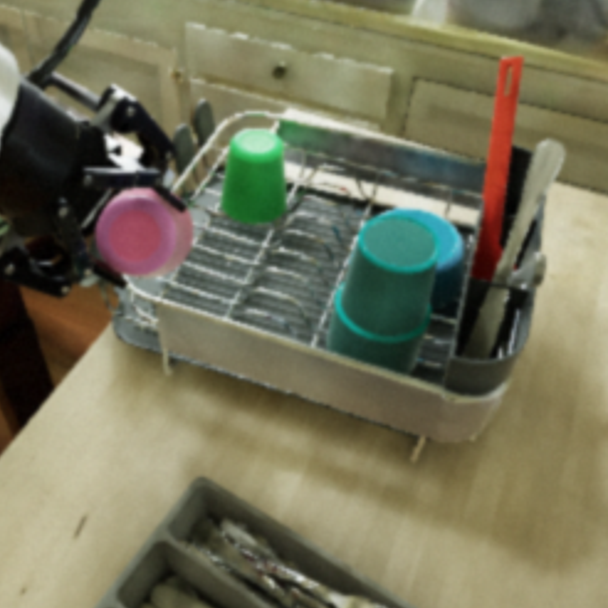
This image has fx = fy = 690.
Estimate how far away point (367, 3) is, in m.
1.26
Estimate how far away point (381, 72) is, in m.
1.33
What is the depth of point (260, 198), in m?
0.75
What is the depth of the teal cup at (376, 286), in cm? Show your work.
True span ≈ 7.1 cm
Edge pixels: (346, 277), (429, 302)
Apparent span = √((429 − 346)² + (302 − 277)²) = 87 px
Distance from the camera = focal length × true span / apparent span = 690 × 7.1 / 87 = 56.3 cm
